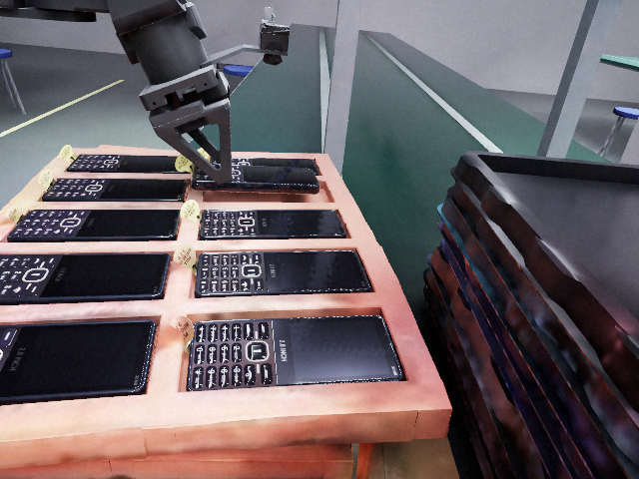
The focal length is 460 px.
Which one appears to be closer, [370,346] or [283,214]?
[370,346]

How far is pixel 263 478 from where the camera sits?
1.081 ft

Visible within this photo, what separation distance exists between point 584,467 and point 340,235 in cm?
23.6

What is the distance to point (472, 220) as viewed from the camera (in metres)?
0.41

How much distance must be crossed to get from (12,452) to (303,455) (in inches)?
7.07

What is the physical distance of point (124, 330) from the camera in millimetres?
280

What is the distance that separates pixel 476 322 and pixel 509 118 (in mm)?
1364

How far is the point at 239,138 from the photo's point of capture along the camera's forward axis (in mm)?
1071

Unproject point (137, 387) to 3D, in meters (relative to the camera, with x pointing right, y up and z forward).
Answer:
(-0.099, -0.081, 0.249)

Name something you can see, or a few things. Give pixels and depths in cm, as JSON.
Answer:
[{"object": "phone", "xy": [240, 181], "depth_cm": 44.8}]

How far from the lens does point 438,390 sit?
0.884 ft

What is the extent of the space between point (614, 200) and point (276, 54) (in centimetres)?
33.7

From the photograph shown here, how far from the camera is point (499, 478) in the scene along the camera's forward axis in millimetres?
305

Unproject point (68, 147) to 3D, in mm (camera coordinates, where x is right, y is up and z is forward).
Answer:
(-283, 104, 514)

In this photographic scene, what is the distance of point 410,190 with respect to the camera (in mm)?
880

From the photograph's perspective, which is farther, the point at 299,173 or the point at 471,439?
the point at 299,173

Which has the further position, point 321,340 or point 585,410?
point 321,340

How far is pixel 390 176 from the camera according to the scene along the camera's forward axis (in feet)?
3.08
